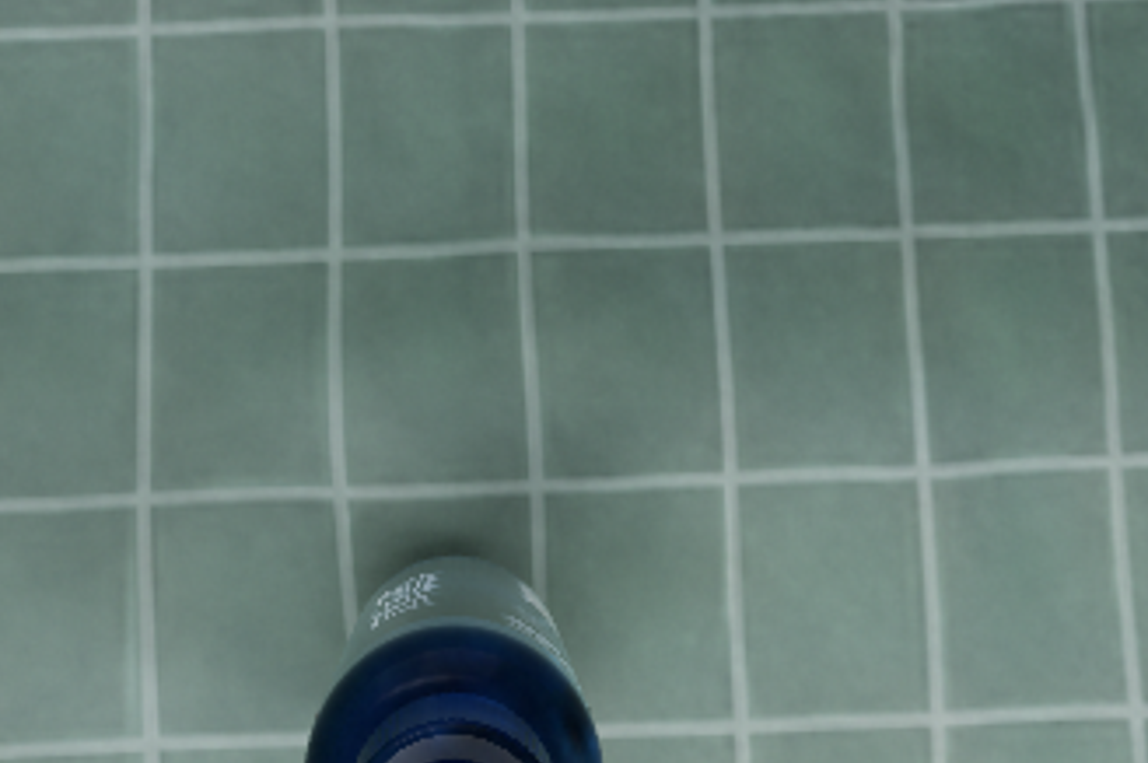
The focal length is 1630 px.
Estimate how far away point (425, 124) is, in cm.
32.7
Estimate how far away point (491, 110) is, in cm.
32.8
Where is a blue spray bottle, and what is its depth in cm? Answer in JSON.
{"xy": [439, 624], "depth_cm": 22.3}
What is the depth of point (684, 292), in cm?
32.4
